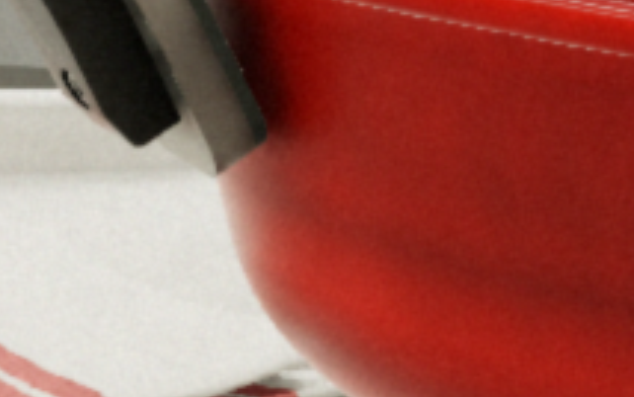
<question>Tell me which of point (x=508, y=155) and point (x=134, y=374) sits nearer to the lens.
A. point (x=508, y=155)
B. point (x=134, y=374)</question>
<answer>A</answer>
<question>Tell me the distance from the viewpoint to point (x=348, y=303).
A. 0.325 m
B. 0.197 m</question>
<answer>B</answer>
<question>closer to camera: point (x=436, y=377) or point (x=63, y=282)?
A. point (x=436, y=377)
B. point (x=63, y=282)</question>
<answer>A</answer>
<question>How much distance separates the camera from point (x=431, y=250)?
A. 0.185 m
B. 0.366 m
C. 0.514 m
D. 0.260 m</question>
<answer>A</answer>
<question>Please tell me the depth of point (x=629, y=96) as seen from the camera.
A. 0.166 m
B. 0.252 m</question>
<answer>A</answer>
